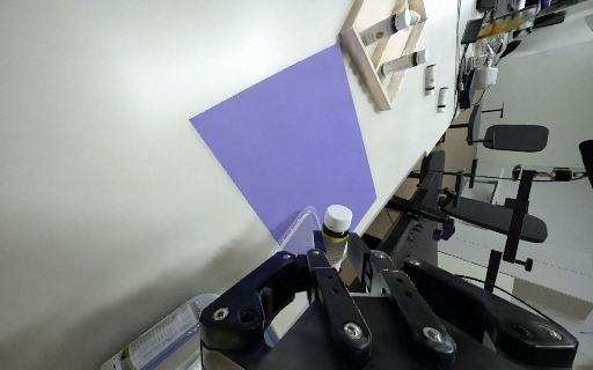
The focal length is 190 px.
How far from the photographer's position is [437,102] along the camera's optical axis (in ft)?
2.11

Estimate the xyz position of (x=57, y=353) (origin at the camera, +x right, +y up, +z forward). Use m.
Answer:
(-0.188, -0.133, 0.147)

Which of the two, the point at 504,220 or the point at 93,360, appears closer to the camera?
the point at 93,360

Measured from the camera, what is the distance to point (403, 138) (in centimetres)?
50.7

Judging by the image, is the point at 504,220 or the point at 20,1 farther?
the point at 504,220

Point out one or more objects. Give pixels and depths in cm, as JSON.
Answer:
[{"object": "grey banded bottle", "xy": [382, 26], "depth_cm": 28.1}, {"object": "purple mat", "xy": [282, 154], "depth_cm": 25.5}, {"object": "small hub", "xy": [475, 30], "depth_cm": 70.0}, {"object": "standing snack package", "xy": [515, 22], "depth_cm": 73.1}, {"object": "white bottle", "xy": [431, 83], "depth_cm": 53.2}]

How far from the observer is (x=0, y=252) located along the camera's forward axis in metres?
0.12

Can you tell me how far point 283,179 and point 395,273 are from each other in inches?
7.53

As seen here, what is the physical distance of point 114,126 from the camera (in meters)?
0.15

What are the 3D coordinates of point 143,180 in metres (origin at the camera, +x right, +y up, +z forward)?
(-0.136, 0.004, 0.165)

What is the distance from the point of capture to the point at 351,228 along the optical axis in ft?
1.31

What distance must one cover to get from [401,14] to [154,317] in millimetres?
478

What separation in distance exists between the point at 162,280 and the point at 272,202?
142mm

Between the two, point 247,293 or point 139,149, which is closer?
point 247,293

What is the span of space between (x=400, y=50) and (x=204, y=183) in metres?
0.50

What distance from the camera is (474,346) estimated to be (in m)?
0.06

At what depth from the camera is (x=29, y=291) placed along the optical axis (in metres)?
0.13

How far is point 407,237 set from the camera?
51.8 cm
